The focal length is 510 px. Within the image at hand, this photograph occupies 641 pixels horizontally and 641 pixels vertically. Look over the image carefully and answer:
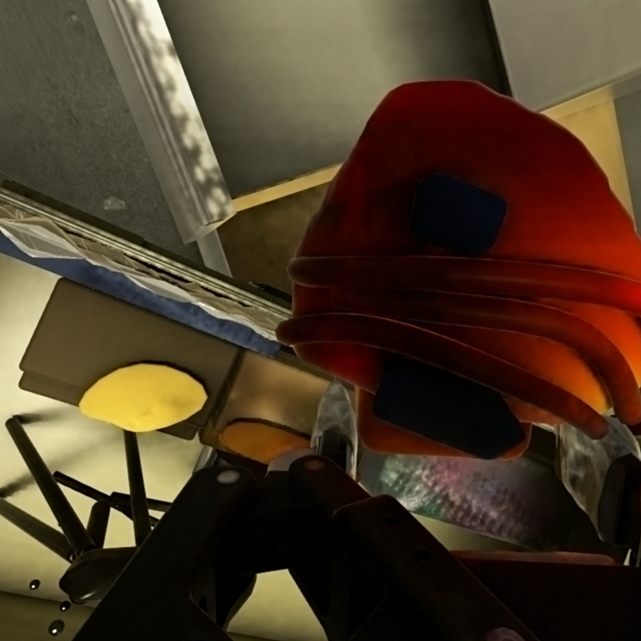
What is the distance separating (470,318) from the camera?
0.10 metres

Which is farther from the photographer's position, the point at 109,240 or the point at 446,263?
the point at 109,240

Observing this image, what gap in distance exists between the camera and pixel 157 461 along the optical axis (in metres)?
0.48

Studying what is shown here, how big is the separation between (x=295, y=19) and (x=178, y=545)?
1.967ft

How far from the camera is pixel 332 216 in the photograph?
10.9 cm

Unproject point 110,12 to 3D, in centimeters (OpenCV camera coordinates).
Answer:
(-12.1, -17.8, 29.7)

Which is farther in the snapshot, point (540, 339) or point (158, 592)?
point (540, 339)

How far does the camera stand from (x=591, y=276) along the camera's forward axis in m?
0.10

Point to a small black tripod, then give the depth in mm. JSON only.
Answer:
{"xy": [99, 566], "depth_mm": 259}

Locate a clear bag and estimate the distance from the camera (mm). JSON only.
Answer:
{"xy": [36, 235], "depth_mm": 244}

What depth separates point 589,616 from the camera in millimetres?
75

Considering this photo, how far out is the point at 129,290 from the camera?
12.37 inches

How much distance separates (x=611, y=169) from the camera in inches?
30.63

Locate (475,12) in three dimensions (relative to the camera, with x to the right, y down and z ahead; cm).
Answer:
(19.5, -38.6, 62.0)

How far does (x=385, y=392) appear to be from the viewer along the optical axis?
0.12 m

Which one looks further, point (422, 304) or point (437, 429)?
point (437, 429)

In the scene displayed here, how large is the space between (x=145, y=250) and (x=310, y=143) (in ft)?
1.07

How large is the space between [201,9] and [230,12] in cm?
3.0
